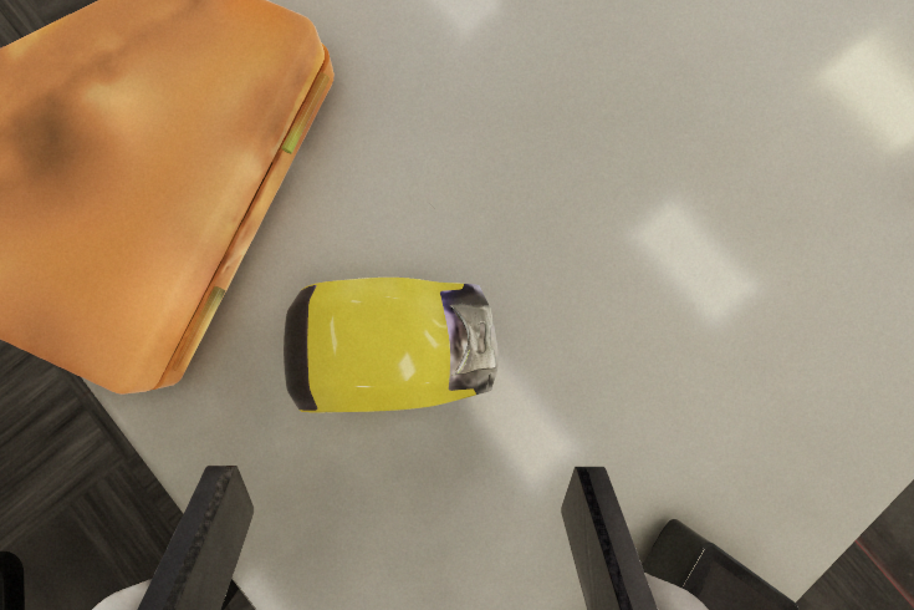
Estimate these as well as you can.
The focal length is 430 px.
- Relative to my fingertips, how far to the side is the orange case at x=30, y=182?
1: left 0.17 m
2: right 0.17 m
- 1
- Does the direction the gripper faces take it within 0.01 m of the point at x=341, y=392?
1: Yes
2: No
- 2
- Forward gap along the gripper's pointing direction between gripper tips and the orange case?
1: 0.17 m
2: 0.10 m
- 2
- How far am I from the point at x=187, y=207, measured at the fingertips?
1: 0.09 m
2: 0.14 m
- 2
- From the tips of the fingers, how far is it to the point at x=212, y=142?
1: 0.16 m
2: 0.07 m
3: 0.04 m
4: 0.02 m
- 1
